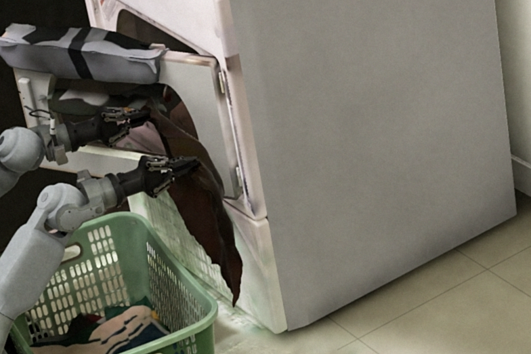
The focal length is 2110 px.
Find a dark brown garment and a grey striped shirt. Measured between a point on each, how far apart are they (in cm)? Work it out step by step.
Dark brown garment: pixel (206, 183), depth ≈ 431.7 cm
Grey striped shirt: pixel (93, 46), depth ≈ 468.1 cm
Difference in the image plane ≈ 39.8 cm
Depth difference = 468.1 - 431.7 = 36.4 cm
Distance = sqrt(difference in the image plane^2 + depth difference^2) = sqrt(39.8^2 + 36.4^2) = 53.9 cm
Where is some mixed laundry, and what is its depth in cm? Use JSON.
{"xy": [91, 319], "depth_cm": 494.7}
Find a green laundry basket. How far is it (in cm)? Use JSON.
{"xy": [133, 265], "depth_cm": 493.0}
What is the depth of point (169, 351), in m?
4.463
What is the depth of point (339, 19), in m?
4.630
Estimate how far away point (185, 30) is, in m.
4.645
